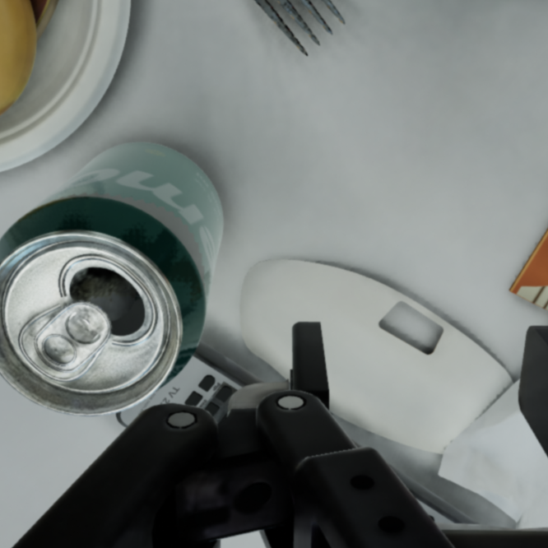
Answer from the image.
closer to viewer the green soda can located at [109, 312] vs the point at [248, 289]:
the green soda can located at [109, 312]
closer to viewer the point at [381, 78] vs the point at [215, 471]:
the point at [215, 471]
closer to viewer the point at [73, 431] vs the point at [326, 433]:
the point at [326, 433]
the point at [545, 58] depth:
28 centimetres
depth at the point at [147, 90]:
29 centimetres
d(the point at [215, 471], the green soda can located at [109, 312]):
10 centimetres
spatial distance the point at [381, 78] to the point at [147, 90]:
10 centimetres
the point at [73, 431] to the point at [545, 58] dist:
27 centimetres
